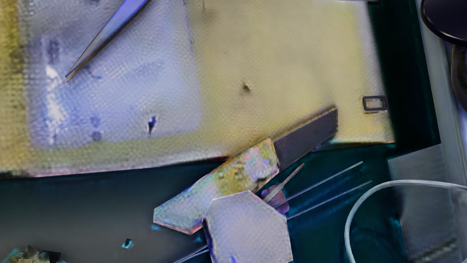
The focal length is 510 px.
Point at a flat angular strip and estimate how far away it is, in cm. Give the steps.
Location: (260, 161)
Opposite edges: (165, 226), (337, 112)
Apparent size = √((337 − 165)² + (226 − 112)²) = 206 px
Physical size ≈ 12.1 cm
Depth = focal length × physical size / apparent size = 510 × 12.1 / 206 = 30.0 cm
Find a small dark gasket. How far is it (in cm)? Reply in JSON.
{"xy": [386, 106], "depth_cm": 31.4}
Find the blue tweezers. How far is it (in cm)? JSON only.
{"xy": [119, 19], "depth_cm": 27.8}
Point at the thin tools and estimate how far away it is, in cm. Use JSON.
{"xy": [294, 195], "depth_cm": 28.2}
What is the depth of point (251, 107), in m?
0.29
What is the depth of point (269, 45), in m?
0.31
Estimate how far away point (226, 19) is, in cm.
30.4
